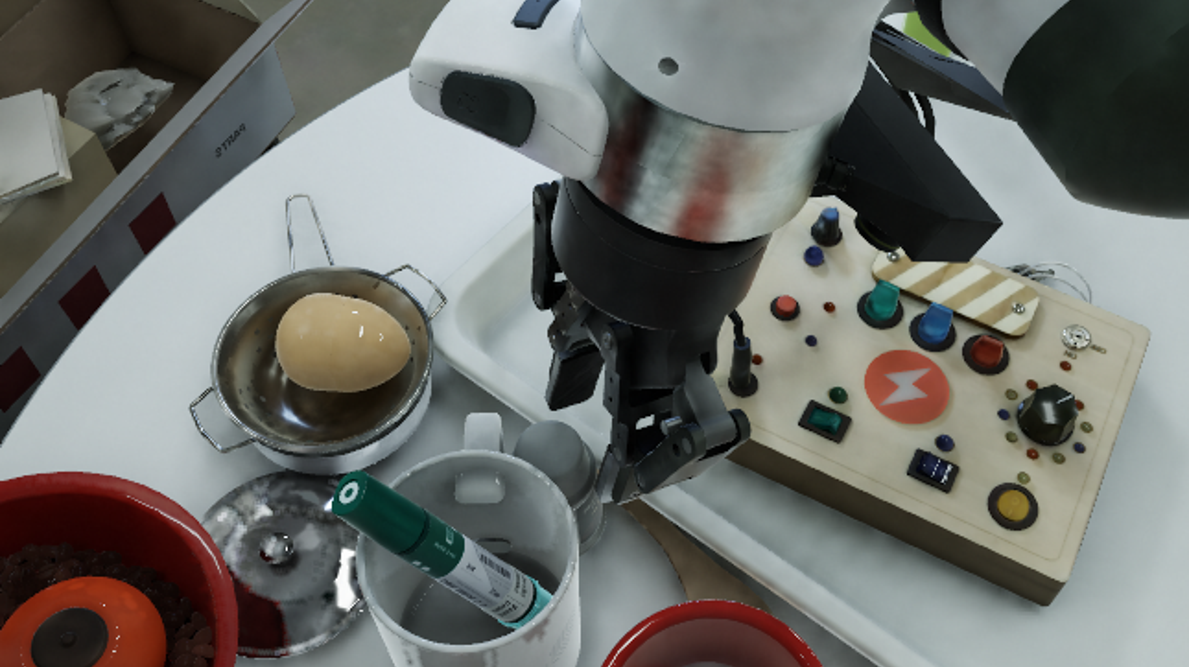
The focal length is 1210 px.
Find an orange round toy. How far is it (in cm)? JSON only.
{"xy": [59, 642], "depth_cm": 46.0}
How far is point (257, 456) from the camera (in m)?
0.575
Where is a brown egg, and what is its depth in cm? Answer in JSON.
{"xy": [332, 360], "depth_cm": 55.4}
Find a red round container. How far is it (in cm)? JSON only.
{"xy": [63, 498], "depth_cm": 50.5}
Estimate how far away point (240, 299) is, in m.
0.624
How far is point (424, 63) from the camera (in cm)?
36.2
